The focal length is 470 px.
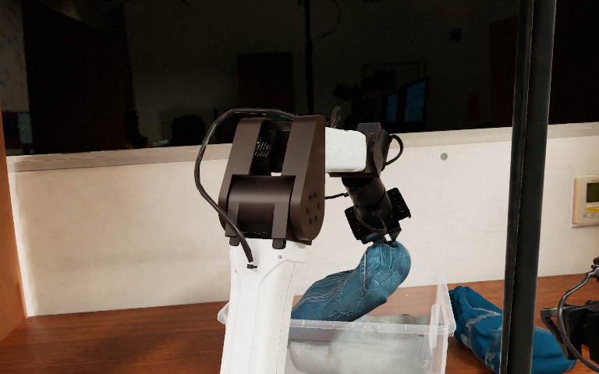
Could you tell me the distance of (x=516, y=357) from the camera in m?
0.373

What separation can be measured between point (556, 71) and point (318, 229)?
101.4 centimetres

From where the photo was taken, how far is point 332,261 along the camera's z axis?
1178mm

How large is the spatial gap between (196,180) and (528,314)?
30.8 centimetres

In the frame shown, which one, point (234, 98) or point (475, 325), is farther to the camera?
point (234, 98)

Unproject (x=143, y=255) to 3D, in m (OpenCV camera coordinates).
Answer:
(-0.378, 0.168, 1.142)

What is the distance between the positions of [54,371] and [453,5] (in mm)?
1181

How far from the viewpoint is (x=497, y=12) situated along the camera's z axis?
1.152 metres

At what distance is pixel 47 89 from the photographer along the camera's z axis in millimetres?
1109

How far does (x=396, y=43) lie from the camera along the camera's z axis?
1.148 m

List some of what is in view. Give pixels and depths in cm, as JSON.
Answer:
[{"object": "dark blue folded jeans", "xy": [315, 303], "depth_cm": 84.3}]

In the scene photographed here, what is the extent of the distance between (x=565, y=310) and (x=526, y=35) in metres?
0.419

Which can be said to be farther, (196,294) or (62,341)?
(196,294)

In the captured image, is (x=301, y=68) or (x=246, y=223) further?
(x=301, y=68)

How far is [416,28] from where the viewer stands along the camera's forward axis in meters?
1.145

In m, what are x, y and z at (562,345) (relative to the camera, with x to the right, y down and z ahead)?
(0.342, 0.206, 0.610)

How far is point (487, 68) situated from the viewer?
117.4cm

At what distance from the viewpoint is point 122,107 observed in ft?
3.700
